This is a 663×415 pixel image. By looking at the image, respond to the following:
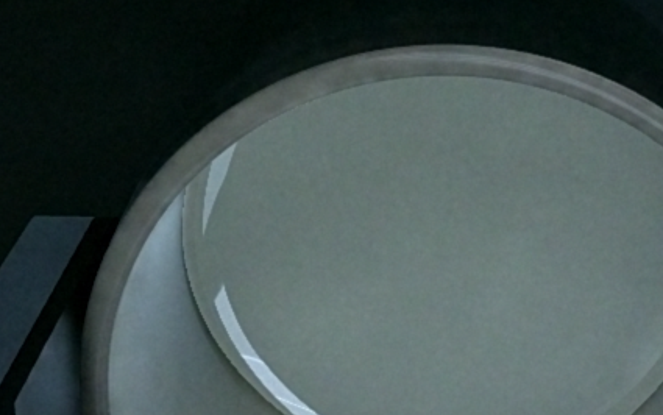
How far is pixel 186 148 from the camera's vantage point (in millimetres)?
132

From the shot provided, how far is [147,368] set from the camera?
15.6cm

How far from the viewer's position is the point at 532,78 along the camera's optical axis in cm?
12.9

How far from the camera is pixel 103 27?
0.200 meters

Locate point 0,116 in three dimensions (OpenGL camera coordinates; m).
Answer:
(-0.037, 0.010, -0.205)

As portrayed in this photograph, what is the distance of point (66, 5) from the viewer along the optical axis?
19.9 centimetres

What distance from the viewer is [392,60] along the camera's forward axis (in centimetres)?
12.9

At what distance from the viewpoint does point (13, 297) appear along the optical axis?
0.136 m

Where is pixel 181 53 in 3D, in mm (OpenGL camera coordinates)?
(-16, 17, -200)

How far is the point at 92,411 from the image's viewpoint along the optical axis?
0.460 feet

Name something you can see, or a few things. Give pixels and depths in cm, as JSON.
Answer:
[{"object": "small cup", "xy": [287, 368], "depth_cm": 17.6}]
